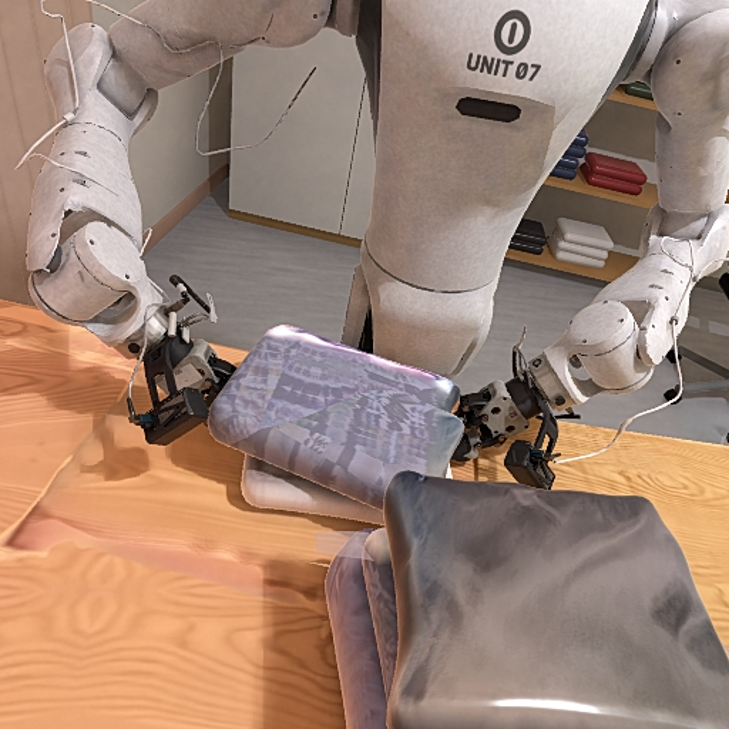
what is distance of the spot at pixel (369, 232) to the camera
[cm] Round it. Reply in plain English.
Estimated at 82 cm.

what is distance of the lavender-grey packet located at (328, 416) to the camera
[cm] Round it. Reply in plain English.
Estimated at 61 cm.

what is distance of the spot at pixel (628, 339) to the camera
[cm] Round it. Reply in plain English.
Estimated at 62 cm.

what is distance of the spot at pixel (661, 706) to the camera
[cm] Round it. Reply in plain English.
Estimated at 34 cm.

